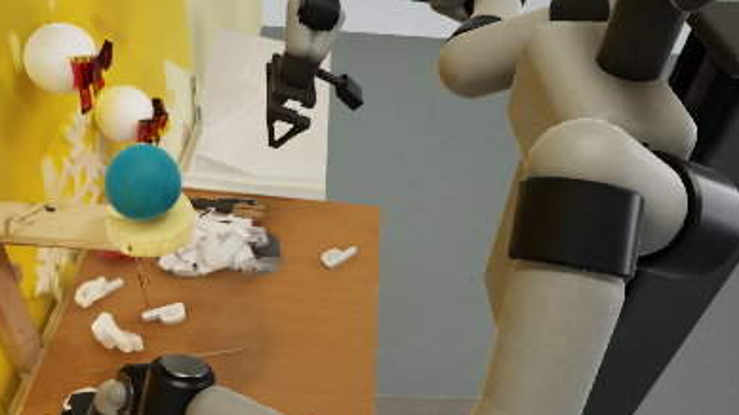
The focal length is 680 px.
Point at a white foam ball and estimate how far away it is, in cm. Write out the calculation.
Pixel: (113, 113)
Edges: (111, 138), (136, 87)
Span in pixels = √((136 − 111)² + (138 − 87)²) = 57 px
True span ≈ 9.8 cm
Depth = focal length × true span ÷ span in pixels = 680 × 9.8 ÷ 57 = 116.9 cm
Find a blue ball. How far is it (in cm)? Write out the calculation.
Pixel: (145, 183)
Edges: (114, 211), (169, 156)
Span in pixels = √((169 − 114)² + (211 − 156)²) = 78 px
True span ≈ 8.1 cm
Depth = focal length × true span ÷ span in pixels = 680 × 8.1 ÷ 78 = 70.6 cm
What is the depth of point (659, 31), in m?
0.580
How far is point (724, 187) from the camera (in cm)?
52.5
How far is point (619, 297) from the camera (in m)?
0.475
